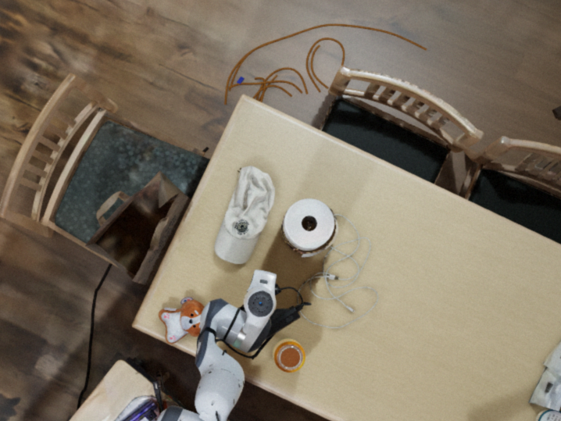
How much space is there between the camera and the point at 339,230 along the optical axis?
14.913ft

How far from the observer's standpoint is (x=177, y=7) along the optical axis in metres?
5.326

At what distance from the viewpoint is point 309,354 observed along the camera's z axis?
452.8 centimetres

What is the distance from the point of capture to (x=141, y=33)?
5319 millimetres

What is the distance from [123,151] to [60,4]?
2.483 ft

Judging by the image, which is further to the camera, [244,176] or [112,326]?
[112,326]

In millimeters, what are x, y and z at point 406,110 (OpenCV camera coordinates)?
(392, -311, 4779)

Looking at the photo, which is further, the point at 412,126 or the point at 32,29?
the point at 32,29

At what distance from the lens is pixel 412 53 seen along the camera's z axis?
534.3cm

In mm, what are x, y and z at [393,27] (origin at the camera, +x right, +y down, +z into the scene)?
(392, -635, 5345)

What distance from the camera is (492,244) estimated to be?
4557 mm

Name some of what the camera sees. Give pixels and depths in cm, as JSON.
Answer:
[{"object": "chair", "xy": [122, 148], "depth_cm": 484.3}, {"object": "white cap", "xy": [240, 235], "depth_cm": 448.0}, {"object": "white paper towel roll", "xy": [289, 225], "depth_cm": 425.4}, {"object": "brown paper bag", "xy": [135, 243], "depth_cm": 483.1}, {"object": "orange jar", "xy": [285, 361], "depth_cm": 452.3}]

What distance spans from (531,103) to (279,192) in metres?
1.231

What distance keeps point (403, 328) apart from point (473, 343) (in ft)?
0.697

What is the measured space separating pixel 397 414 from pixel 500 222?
64.2cm

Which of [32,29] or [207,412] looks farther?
[32,29]

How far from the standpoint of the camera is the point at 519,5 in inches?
211.06

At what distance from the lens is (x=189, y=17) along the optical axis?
5.326 meters
